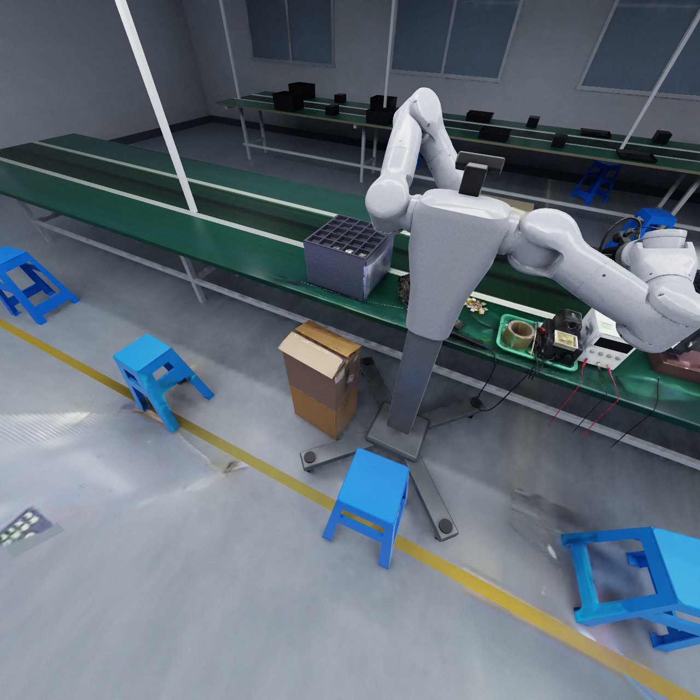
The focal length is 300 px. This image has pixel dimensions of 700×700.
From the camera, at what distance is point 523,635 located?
45.87 inches

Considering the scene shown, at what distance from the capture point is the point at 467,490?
1.52 meters

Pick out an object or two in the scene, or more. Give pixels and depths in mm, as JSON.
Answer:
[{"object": "carton", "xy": [325, 416], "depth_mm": 1567}, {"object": "grey compartment tray", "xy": [365, 243], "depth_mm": 1241}, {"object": "cardboard box", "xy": [326, 360], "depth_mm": 1288}, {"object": "blue plastic stool", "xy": [671, 561], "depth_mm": 958}]

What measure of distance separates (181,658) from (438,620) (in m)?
0.96

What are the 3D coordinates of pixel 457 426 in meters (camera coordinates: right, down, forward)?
(0.625, 0.444, 1.763)

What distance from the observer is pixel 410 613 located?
3.939 feet

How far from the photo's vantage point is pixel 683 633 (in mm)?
1085

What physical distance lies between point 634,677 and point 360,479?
48.06 inches

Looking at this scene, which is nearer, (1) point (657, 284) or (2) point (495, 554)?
(1) point (657, 284)

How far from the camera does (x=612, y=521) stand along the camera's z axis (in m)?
1.44

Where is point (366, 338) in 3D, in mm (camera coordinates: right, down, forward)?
(123, -82, 2228)

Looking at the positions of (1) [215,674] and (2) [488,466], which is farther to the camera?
(2) [488,466]

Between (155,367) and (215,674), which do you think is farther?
(155,367)

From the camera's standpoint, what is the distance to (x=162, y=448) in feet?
5.34

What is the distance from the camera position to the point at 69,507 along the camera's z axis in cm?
142.5

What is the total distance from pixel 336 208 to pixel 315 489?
168.0cm

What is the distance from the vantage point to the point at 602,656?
1.13 meters

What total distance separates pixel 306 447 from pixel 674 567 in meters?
1.45
